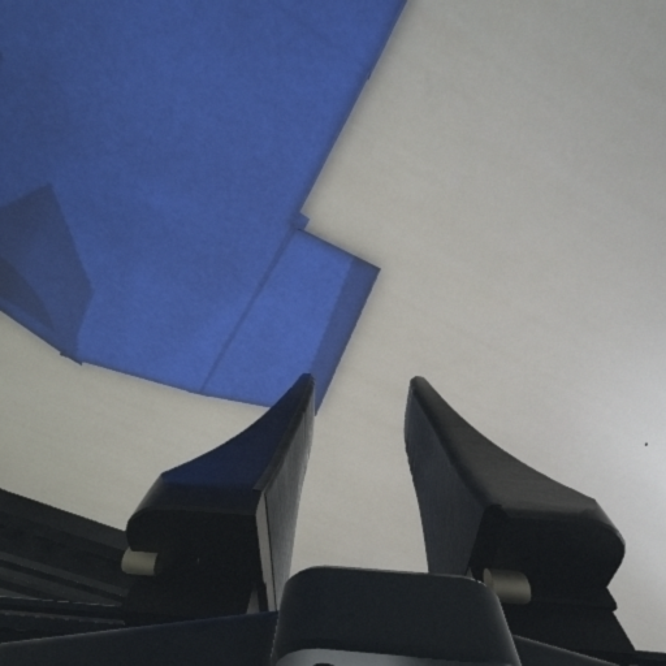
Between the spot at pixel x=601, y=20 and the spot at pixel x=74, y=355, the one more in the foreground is the spot at pixel x=601, y=20.
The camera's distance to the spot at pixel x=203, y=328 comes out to 19 cm.
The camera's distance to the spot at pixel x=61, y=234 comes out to 17 cm.
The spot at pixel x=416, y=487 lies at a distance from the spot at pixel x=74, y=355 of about 20 cm.
